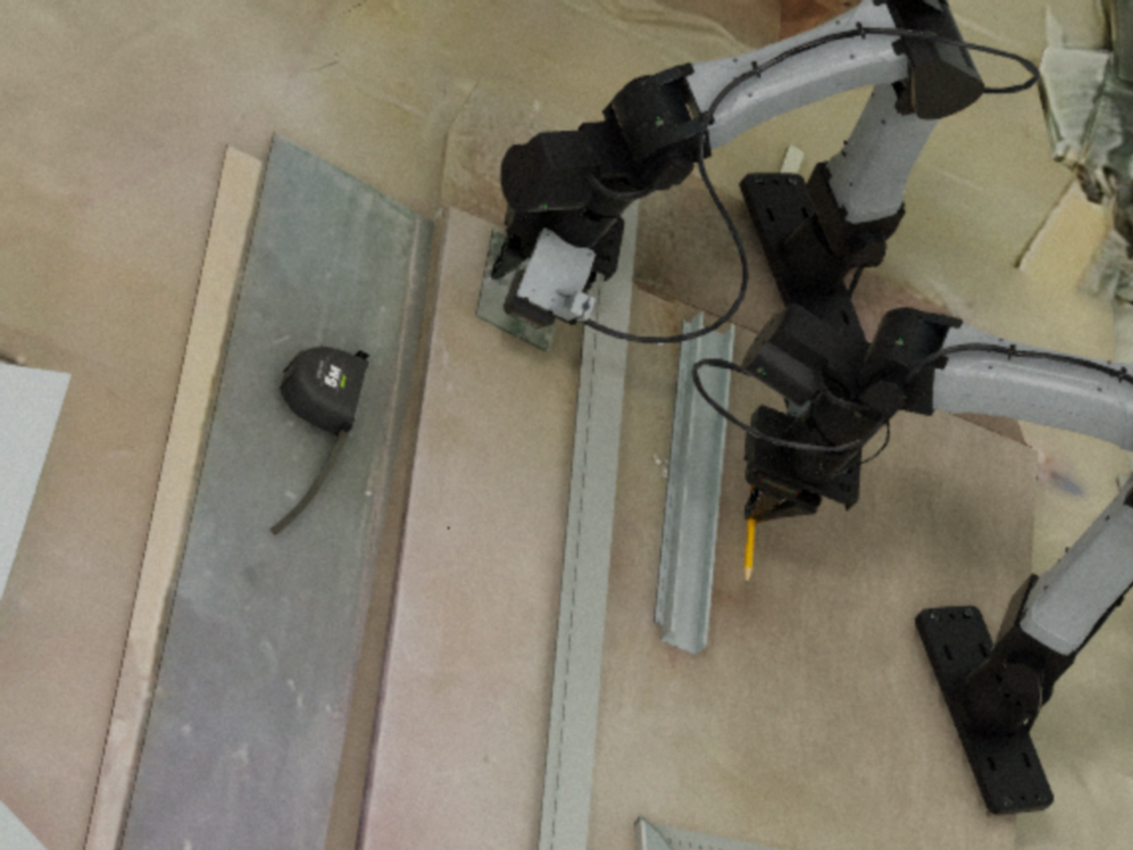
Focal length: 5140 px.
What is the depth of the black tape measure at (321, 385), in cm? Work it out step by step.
True span ~ 6.8 cm
Edges: (312, 423), (331, 346)
Apparent span = sqrt((331 - 312)**2 + (423 - 346)**2) = 79 px
Distance = focal length * true span / apparent span = 5140 * 6.8 / 79 = 442.4 cm
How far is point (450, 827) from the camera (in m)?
4.159
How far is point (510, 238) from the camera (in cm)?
439.8
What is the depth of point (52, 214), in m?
4.314
